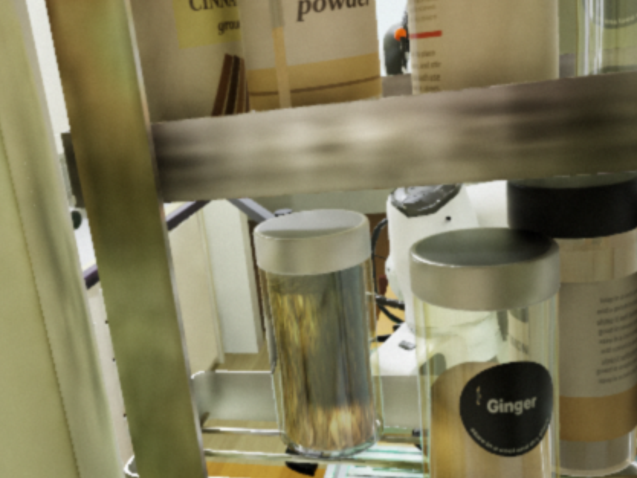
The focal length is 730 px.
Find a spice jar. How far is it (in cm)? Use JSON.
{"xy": [324, 313], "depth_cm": 26.7}
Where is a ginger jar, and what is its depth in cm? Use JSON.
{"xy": [489, 454], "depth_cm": 22.5}
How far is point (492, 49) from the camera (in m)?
0.210
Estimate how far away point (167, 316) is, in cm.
23.5
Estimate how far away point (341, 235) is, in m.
0.260
